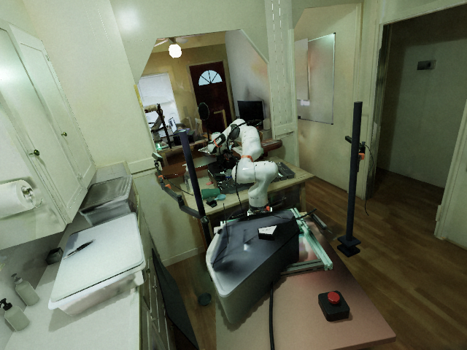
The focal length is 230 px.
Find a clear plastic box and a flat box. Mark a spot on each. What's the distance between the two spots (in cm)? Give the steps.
Clear plastic box: pixel (122, 207), depth ≈ 153.0 cm
Flat box: pixel (88, 300), depth ≈ 103.1 cm
Offset in the image plane ≈ 36.3 cm
Depth offset = 153.0 - 103.1 = 49.9 cm
Total distance = sqrt(offset in the image plane^2 + depth offset^2) = sqrt(36.3^2 + 49.9^2) = 61.7 cm
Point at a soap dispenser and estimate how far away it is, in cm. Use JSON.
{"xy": [22, 289], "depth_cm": 109.2}
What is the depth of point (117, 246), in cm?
123.0
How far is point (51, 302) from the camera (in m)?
0.96
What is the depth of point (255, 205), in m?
1.30
